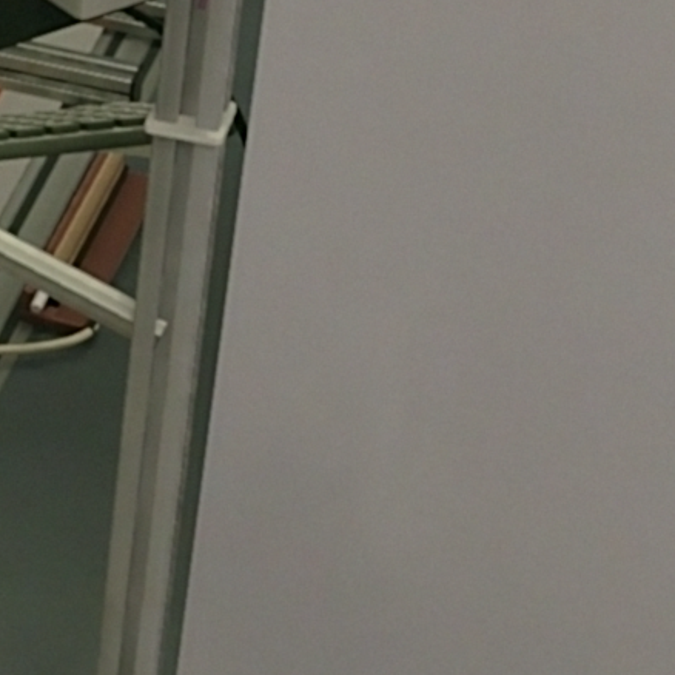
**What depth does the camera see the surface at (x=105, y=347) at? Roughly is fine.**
The camera is 223 cm from the surface at (x=105, y=347).

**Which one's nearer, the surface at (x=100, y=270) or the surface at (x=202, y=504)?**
It's the surface at (x=202, y=504).

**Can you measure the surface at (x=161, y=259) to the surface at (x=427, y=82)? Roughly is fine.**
About 17 cm.

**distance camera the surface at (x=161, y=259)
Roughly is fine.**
About 158 cm from the camera.

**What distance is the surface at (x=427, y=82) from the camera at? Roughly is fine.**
149 cm or so.

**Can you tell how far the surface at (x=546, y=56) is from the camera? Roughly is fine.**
It's about 148 cm away.

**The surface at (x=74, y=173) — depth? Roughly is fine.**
Approximately 240 cm.

